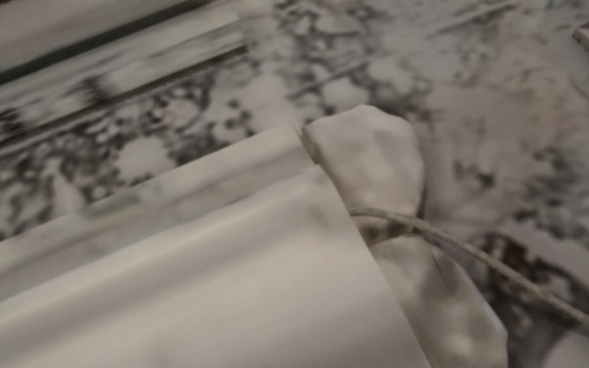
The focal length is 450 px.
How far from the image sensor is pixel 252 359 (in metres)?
0.09

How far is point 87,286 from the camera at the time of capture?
0.11 metres

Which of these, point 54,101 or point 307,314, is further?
point 54,101

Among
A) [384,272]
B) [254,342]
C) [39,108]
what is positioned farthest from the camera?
[39,108]

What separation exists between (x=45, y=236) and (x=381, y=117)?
10.3 cm

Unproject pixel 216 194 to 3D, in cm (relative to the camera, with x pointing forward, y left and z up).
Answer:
(12.6, 2.2, -0.3)

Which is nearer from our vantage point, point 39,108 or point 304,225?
point 304,225

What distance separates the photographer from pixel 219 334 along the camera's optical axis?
9.6 centimetres

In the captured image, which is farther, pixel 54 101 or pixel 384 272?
pixel 54 101

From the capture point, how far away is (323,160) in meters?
0.13

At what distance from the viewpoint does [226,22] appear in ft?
0.51

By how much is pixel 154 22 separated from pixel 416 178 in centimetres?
10.9

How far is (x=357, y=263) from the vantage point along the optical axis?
0.10 m

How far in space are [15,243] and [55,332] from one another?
38mm

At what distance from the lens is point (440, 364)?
0.332 feet

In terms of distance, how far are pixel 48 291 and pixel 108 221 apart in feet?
0.08

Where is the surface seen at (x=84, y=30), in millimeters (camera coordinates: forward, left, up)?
(159, 75, 55)

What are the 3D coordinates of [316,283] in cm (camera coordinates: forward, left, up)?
(9.9, -0.5, -2.2)

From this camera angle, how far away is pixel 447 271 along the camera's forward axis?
4.24 inches

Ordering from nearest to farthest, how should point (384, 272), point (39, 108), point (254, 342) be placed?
point (254, 342) < point (384, 272) < point (39, 108)

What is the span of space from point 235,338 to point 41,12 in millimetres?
138

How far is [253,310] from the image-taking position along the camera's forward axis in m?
0.10

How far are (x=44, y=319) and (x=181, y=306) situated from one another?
0.03 m
